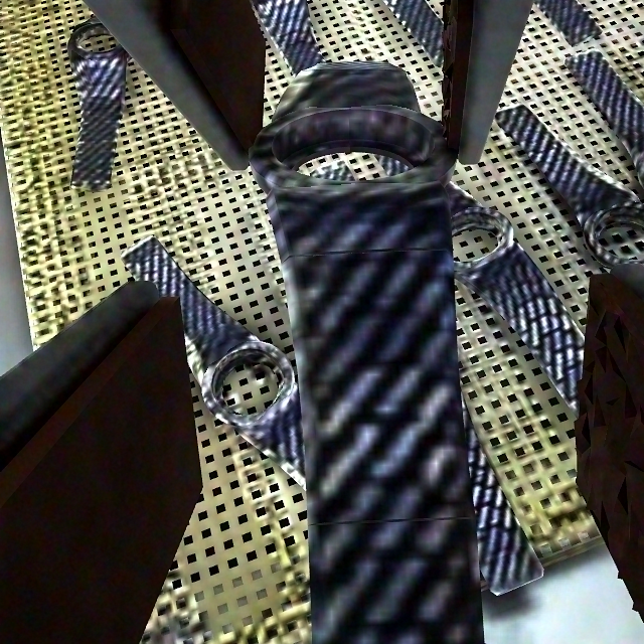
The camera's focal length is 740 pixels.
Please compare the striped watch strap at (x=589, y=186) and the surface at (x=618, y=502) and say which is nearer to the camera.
That would be the surface at (x=618, y=502).

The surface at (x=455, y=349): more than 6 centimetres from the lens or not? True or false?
true

